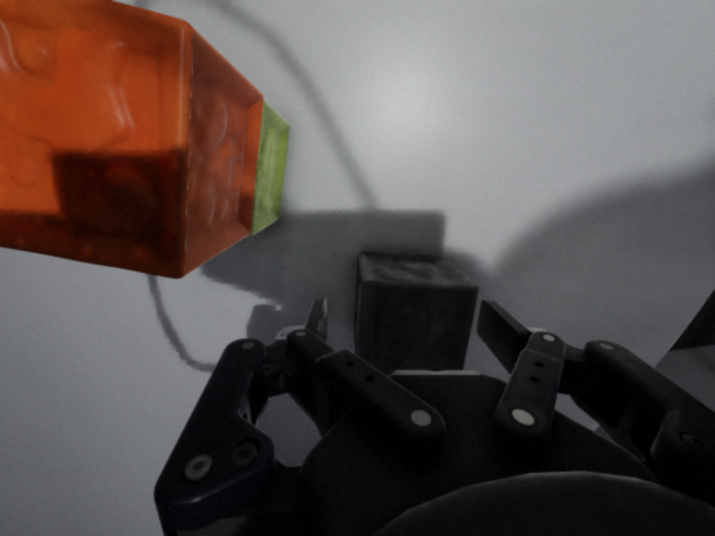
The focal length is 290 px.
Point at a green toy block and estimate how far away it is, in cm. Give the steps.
Location: (271, 133)
Edges: (262, 228), (276, 112)
Size in the image = √((276 − 262)² + (228 − 112)²) = 117 px
Real size ≈ 5.2 cm
Depth = focal length × real size ÷ size in the image = 290 × 5.2 ÷ 117 = 12.9 cm
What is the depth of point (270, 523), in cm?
6.2
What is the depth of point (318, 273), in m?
0.183
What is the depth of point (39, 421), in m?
0.212
